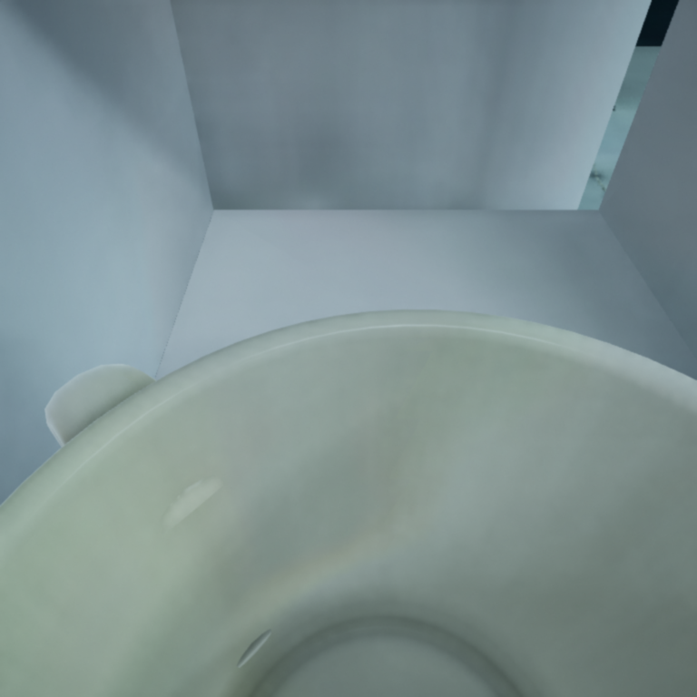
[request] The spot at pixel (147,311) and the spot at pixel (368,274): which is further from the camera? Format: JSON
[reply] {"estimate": "spot at pixel (368,274)"}
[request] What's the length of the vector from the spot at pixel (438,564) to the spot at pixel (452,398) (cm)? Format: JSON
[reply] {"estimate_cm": 5.0}
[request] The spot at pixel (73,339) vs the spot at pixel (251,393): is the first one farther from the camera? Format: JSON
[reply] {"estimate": true}
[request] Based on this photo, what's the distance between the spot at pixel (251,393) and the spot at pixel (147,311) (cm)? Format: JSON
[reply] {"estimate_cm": 18.6}
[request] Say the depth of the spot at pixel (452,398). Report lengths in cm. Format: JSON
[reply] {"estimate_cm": 6.8}
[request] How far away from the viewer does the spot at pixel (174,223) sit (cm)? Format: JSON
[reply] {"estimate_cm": 26.2}
